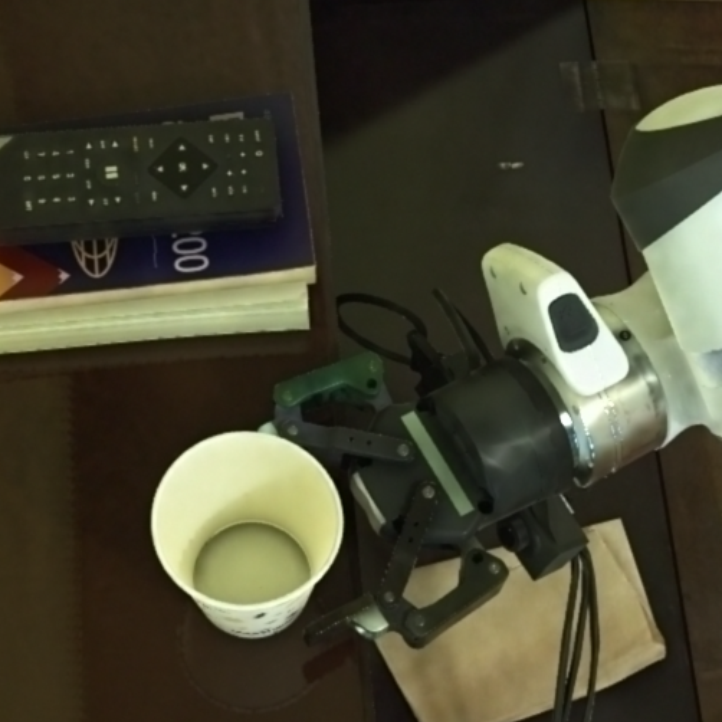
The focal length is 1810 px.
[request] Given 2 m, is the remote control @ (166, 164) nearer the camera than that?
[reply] Yes
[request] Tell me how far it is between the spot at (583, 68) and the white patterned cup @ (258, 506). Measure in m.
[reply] About 0.581 m
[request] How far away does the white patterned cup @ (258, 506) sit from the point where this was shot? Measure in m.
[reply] About 0.933 m
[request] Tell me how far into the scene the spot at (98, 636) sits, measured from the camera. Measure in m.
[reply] About 0.932 m
